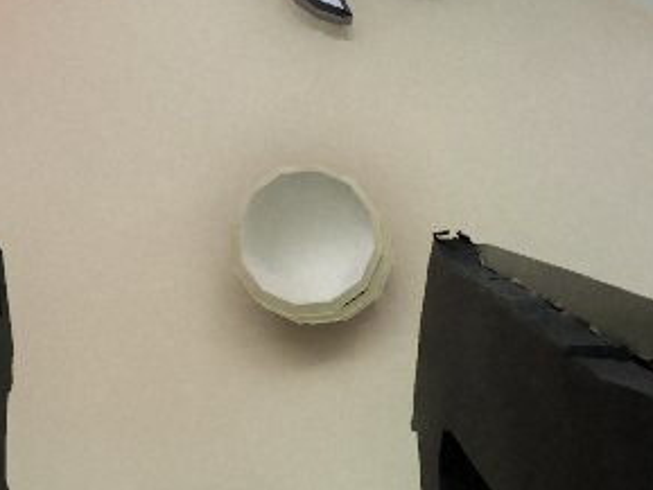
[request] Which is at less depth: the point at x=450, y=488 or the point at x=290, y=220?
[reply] point at x=450, y=488
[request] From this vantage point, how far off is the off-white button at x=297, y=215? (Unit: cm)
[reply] 11.5
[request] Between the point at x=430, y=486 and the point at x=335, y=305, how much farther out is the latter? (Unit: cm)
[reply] 4.5
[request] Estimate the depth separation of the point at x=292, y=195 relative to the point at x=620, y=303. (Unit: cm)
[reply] 6.4
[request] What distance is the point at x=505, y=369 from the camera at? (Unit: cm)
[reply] 5.0
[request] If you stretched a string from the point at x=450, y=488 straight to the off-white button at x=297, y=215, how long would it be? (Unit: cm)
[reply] 5.3
